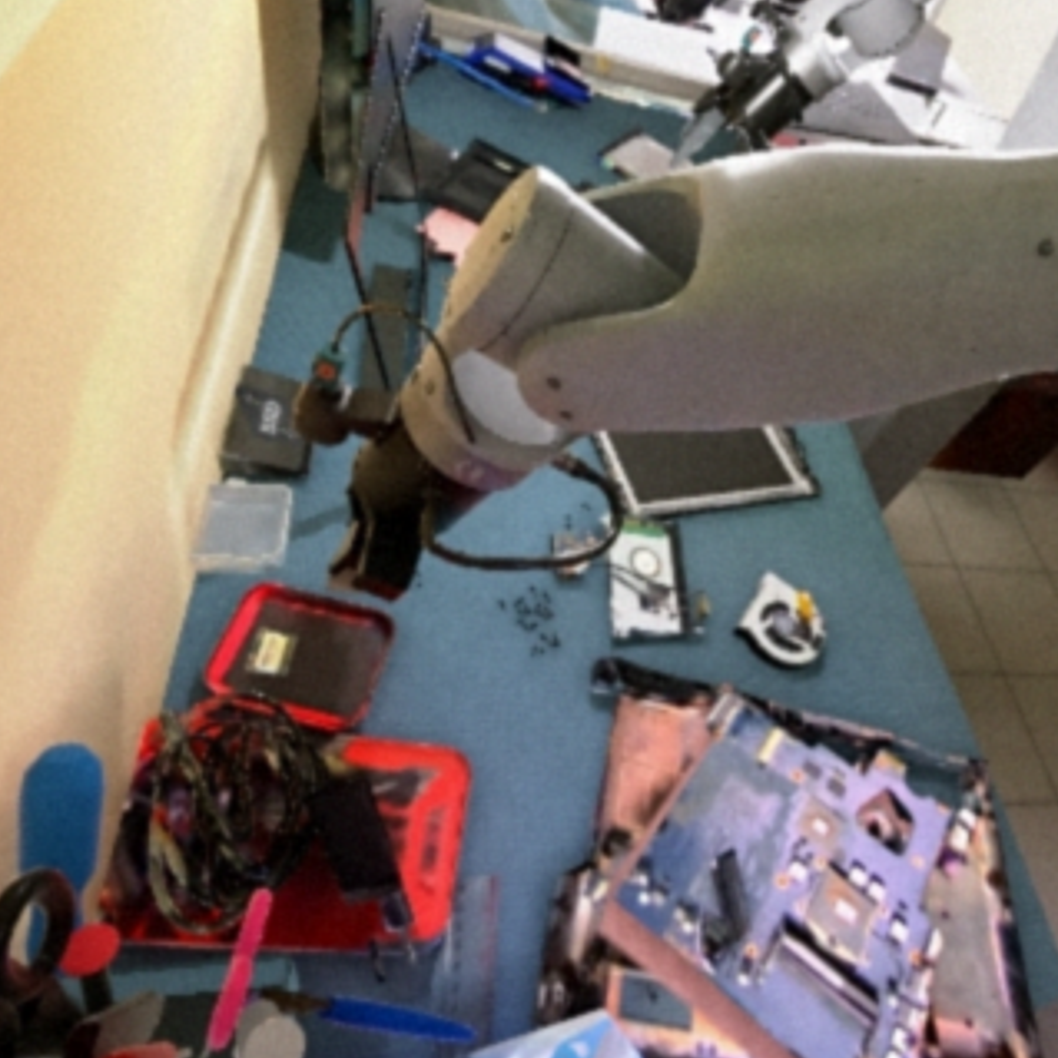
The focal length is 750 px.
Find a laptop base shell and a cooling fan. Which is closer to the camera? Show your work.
Laptop base shell: pixel (694, 1039), depth: about 42.4 cm
Cooling fan: pixel (794, 631), depth: about 62.4 cm
Comparison: 42.4 < 62.4
Closer: laptop base shell
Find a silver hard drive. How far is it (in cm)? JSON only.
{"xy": [655, 555], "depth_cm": 62.6}
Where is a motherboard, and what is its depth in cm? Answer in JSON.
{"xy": [747, 890], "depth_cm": 47.2}
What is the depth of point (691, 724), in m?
0.549
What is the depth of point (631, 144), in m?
1.049
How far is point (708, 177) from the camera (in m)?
0.307
